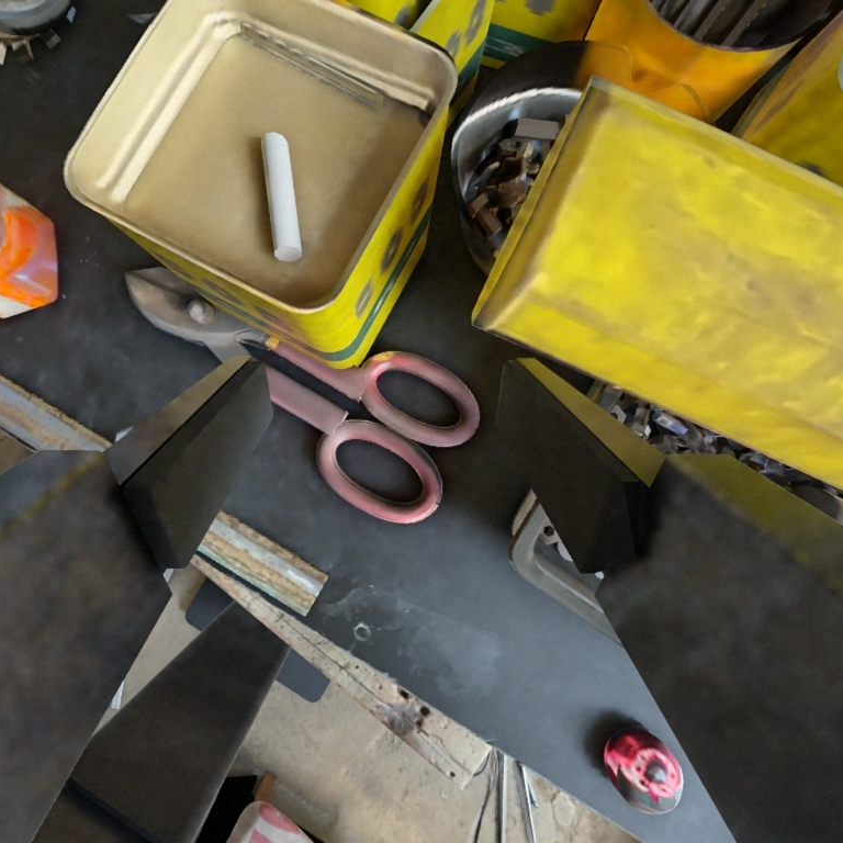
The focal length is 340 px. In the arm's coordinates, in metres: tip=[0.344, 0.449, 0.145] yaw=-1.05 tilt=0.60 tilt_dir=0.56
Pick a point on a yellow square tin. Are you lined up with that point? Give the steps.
Yellow square tin: pixel (368, 321)
Spot straight below the gripper: (388, 429)
Offset right in the picture ≈ -0.013 m
Offset up in the picture ≈ 0.062 m
Picture right, in the arm's axes = (cos(yaw), sin(yaw)) = (cos(-1.05), sin(-1.05)) = (0.498, -0.867)
Picture up, in the arm's axes = (-sin(yaw), cos(yaw)) = (0.867, 0.498)
Move = offset right × picture right + offset up × picture up = -0.013 × (0.498, -0.867) + 0.062 × (0.867, 0.498) = (0.047, 0.042) m
Target = tip + move = (0.344, 0.449) + (0.047, 0.042) = (0.391, 0.491) m
Distance to move = √(0.047² + 0.042²) = 0.063 m
Lined up (within 0.02 m)? 0.063 ≥ 0.02, so no
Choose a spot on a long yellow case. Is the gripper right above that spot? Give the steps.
Long yellow case: pixel (710, 233)
Spot straight below the gripper: (388, 429)
Offset right in the picture ≈ 0.102 m
Offset up in the picture ≈ 0.056 m
Picture right, in the arm's axes = (cos(yaw), sin(yaw)) = (cos(-1.05), sin(-1.05)) = (0.498, -0.867)
Picture up, in the arm's axes = (-sin(yaw), cos(yaw)) = (0.867, 0.498)
Move = offset right × picture right + offset up × picture up = 0.102 × (0.498, -0.867) + 0.056 × (0.867, 0.498) = (0.099, -0.061) m
Target = tip + move = (0.344, 0.449) + (0.099, -0.061) = (0.443, 0.388) m
Distance to move = √(0.099² + (-0.061)²) = 0.116 m
Lined up (within 0.02 m)? 0.116 ≥ 0.02, so no
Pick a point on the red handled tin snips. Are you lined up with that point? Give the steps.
Red handled tin snips: pixel (147, 289)
Spot straight below the gripper: (388, 429)
Offset right in the picture ≈ -0.172 m
Offset up in the picture ≈ 0.099 m
Picture right, in the arm's axes = (cos(yaw), sin(yaw)) = (cos(-1.05), sin(-1.05)) = (0.498, -0.867)
Picture up, in the arm's axes = (-sin(yaw), cos(yaw)) = (0.867, 0.498)
Move = offset right × picture right + offset up × picture up = -0.172 × (0.498, -0.867) + 0.099 × (0.867, 0.498) = (0.000, 0.198) m
Target = tip + move = (0.344, 0.449) + (0.000, 0.198) = (0.344, 0.647) m
Distance to move = √(0.000² + 0.198²) = 0.198 m
Lined up (within 0.02 m)? 0.198 ≥ 0.02, so no
